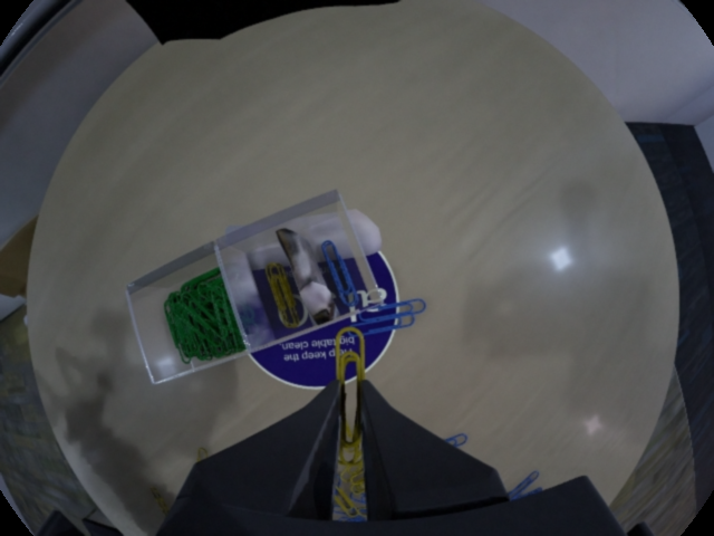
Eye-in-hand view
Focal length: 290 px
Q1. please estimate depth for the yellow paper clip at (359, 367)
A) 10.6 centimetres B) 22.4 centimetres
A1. A

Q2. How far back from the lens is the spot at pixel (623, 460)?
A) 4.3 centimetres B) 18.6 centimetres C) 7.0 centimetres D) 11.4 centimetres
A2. B

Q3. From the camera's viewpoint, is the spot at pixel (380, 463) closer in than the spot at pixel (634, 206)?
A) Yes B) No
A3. A

